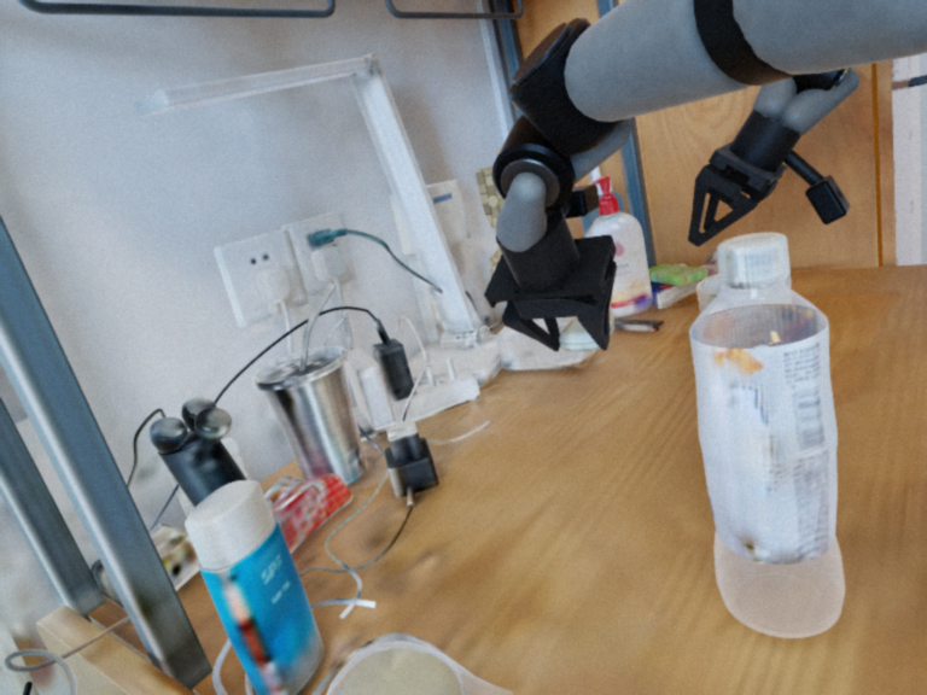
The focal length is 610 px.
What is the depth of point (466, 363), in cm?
76.2
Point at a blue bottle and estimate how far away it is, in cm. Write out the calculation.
Pixel: (273, 615)
Endpoints: (225, 629), (306, 595)
Size in the image = sqrt((306 - 225)^2 + (629 - 595)^2) = 88 px
Physical size: about 4.8 cm
Distance = focal length * physical size / size in the image = 610 * 4.8 / 88 = 33.3 cm
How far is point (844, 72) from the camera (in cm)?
60.2
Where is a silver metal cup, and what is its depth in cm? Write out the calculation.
Pixel: (307, 419)
Endpoints: (288, 443), (356, 421)
Size in the image = sqrt((356 - 288)^2 + (443 - 421)^2) = 71 px
Physical size: about 6.5 cm
Distance = focal length * physical size / size in the image = 610 * 6.5 / 71 = 55.8 cm
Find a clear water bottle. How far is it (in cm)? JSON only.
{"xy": [799, 574], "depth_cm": 29.9}
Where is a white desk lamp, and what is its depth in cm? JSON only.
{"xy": [471, 337], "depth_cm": 81.6}
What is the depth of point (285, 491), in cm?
54.2
